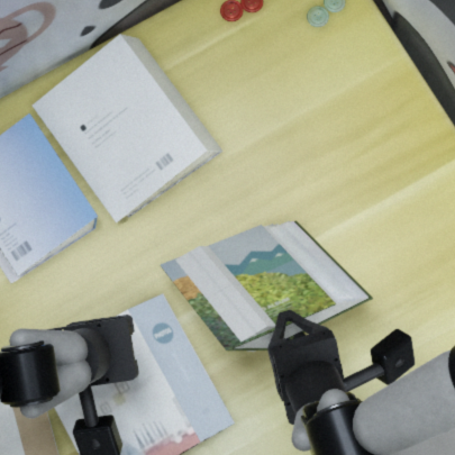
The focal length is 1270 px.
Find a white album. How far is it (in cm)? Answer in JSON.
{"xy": [130, 100], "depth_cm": 154.0}
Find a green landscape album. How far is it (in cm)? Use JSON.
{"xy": [298, 267], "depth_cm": 143.4}
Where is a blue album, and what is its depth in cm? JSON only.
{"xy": [51, 218], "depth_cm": 151.5}
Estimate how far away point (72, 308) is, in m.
1.53
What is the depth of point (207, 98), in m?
1.58
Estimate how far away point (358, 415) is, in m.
1.10
